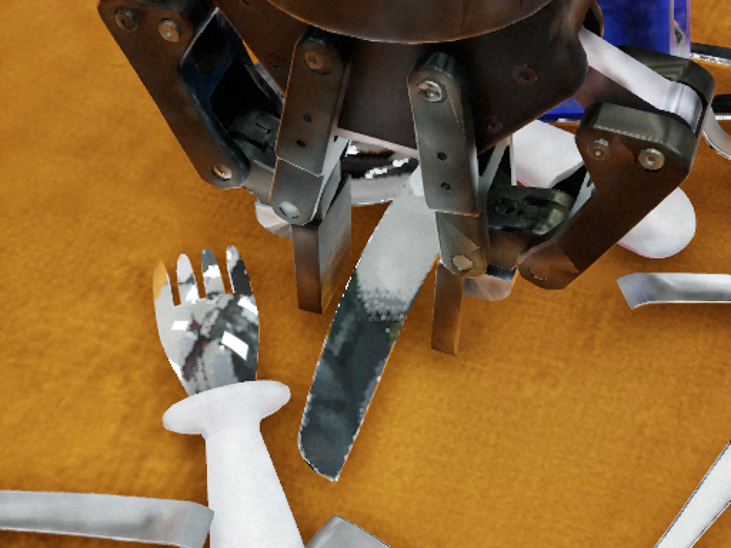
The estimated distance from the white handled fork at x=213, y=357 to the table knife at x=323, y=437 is 38 mm.
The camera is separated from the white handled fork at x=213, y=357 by 329 mm.
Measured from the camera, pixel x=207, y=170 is 316 mm away.
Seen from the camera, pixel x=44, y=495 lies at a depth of 306 mm.
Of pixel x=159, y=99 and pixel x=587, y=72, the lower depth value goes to pixel x=587, y=72.
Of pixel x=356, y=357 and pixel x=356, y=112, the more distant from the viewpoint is pixel x=356, y=357.
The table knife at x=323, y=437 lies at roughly 314 mm from the camera.
